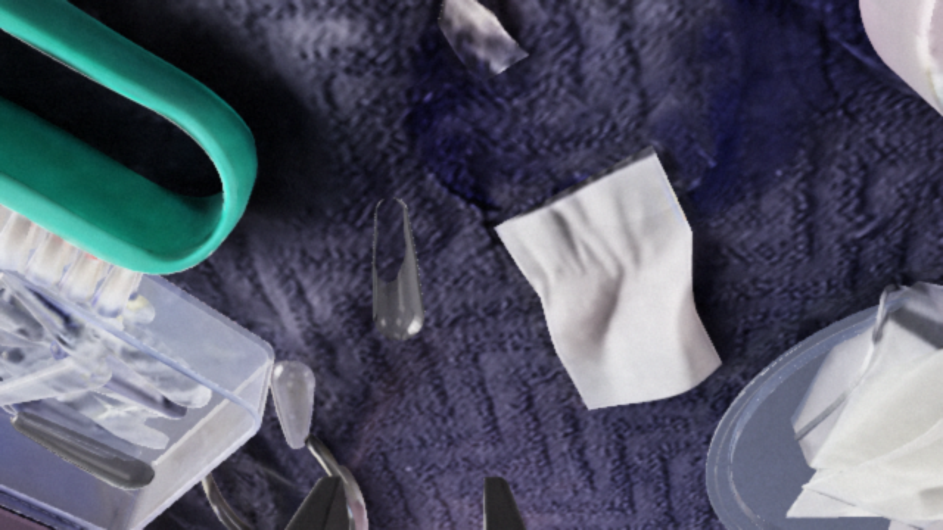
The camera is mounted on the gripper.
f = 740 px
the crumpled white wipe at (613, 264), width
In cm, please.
3.5
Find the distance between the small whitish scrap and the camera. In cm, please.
12.3
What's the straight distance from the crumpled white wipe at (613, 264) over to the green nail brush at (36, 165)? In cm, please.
10.8
